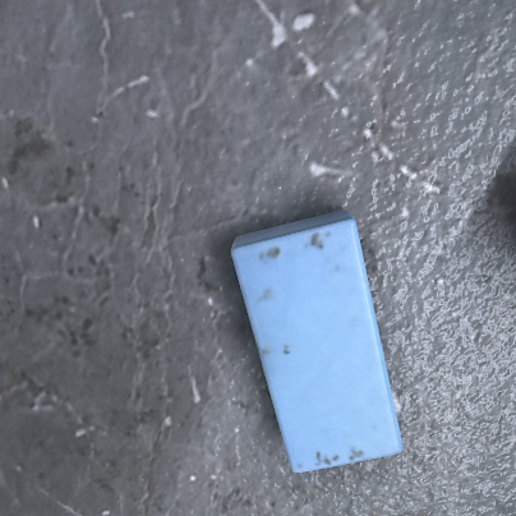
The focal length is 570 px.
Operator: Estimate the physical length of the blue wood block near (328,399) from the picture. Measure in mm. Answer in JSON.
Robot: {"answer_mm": 62}
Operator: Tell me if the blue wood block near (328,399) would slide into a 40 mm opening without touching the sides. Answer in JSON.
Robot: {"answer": true}
